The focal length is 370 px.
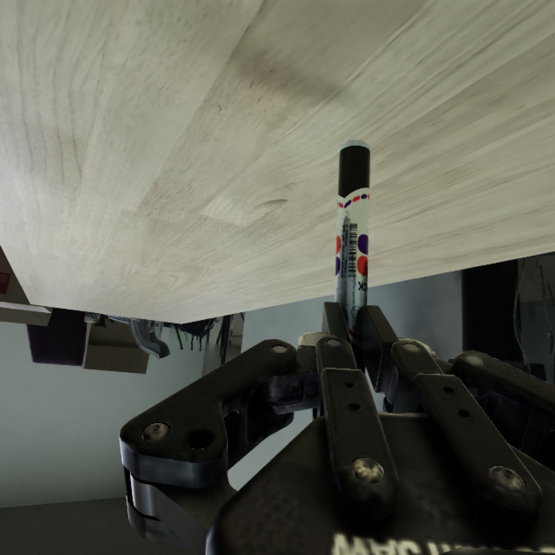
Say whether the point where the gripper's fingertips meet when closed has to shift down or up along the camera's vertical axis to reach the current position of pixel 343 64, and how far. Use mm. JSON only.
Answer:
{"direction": "up", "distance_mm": 119}

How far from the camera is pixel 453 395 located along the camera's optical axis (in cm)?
9.2

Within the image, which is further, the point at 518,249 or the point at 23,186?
the point at 518,249

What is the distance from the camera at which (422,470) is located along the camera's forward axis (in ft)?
0.256

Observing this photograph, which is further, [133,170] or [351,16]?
[133,170]

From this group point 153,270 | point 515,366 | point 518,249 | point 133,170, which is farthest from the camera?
point 515,366

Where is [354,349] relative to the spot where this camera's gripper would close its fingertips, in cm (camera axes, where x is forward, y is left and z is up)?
(-0.9, 0.0, -1.0)

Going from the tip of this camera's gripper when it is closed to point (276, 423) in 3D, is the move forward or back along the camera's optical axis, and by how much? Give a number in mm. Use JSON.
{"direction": "back", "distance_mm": 52}

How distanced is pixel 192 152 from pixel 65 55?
8.9 cm

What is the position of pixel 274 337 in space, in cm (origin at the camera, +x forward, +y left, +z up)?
(213.5, 1.7, -34.5)

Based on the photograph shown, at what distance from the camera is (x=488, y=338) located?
4.571ft

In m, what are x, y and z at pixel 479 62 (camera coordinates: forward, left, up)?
(0.165, -0.089, 0.095)

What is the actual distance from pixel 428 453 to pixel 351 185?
12.5 cm

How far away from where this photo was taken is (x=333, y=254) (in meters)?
0.449

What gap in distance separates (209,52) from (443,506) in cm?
18.9

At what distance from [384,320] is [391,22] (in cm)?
12.0

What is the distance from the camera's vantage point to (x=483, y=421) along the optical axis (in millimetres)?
84

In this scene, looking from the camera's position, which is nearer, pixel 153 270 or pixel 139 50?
pixel 139 50

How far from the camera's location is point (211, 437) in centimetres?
8.3

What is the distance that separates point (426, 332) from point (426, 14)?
1955 mm

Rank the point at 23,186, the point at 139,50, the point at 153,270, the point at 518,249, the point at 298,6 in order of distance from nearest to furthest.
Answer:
1. the point at 298,6
2. the point at 139,50
3. the point at 23,186
4. the point at 518,249
5. the point at 153,270

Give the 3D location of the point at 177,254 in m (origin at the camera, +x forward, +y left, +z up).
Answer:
(0.507, 0.136, 0.031)

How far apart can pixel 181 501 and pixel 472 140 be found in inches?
9.12

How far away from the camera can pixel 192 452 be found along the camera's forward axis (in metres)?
0.077

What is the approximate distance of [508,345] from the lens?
1371 millimetres

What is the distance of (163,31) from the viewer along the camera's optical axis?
0.534 feet

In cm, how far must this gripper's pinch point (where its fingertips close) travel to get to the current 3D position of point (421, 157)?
13.3
